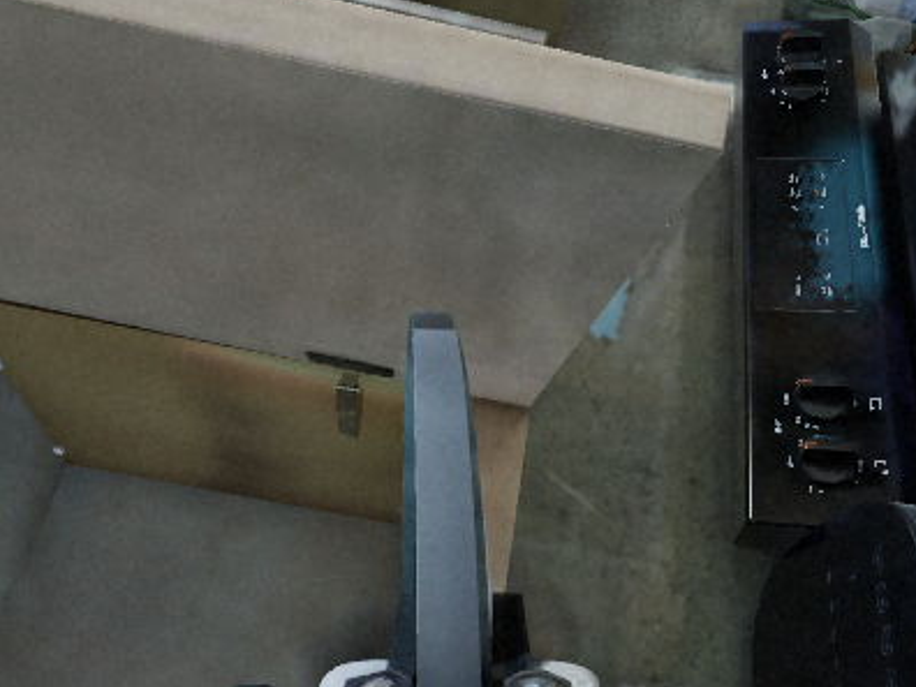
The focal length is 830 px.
**Question:** How far apart sideways are the gripper tips and the wooden cabinet door near (91, 84), and in what direction? A rough figure will do.
**Answer:** left: 11 cm

**Question:** Robot, how far forward along the approach axis is the wooden cabinet door near (91, 84) from your fingertips? A rough figure will do.
**Answer:** 10 cm

**Question:** End effector frame, image vertical: up or down toward the wooden cabinet door near (91, 84)?
**Answer:** up

